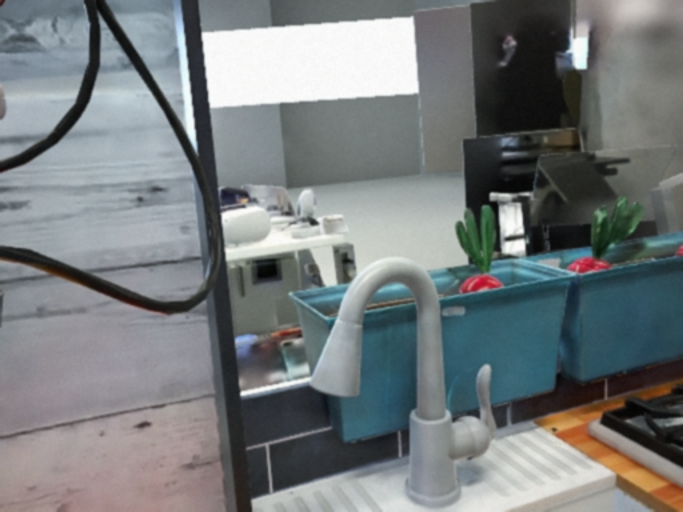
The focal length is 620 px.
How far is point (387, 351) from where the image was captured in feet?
1.78

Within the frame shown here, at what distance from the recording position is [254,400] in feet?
1.78

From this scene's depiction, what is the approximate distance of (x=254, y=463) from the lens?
552 mm

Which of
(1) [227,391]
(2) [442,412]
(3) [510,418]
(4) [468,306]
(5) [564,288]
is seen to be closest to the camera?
(1) [227,391]

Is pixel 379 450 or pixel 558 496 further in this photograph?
pixel 379 450

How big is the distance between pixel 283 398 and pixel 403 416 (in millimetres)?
110

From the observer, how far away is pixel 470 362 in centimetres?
58.1

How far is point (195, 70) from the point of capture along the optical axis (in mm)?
422

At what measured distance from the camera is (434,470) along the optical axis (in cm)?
52.5

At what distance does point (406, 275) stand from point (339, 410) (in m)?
0.14

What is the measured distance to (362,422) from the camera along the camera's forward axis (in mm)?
549

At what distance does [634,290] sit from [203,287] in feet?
1.69

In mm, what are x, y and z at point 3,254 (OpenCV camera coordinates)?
(-115, -1, 211)

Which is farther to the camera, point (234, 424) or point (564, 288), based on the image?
point (564, 288)

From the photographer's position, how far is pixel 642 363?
67.2cm

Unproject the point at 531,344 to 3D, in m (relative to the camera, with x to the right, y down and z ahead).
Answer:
(0.185, 0.086, 0.606)

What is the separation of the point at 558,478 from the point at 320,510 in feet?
0.71
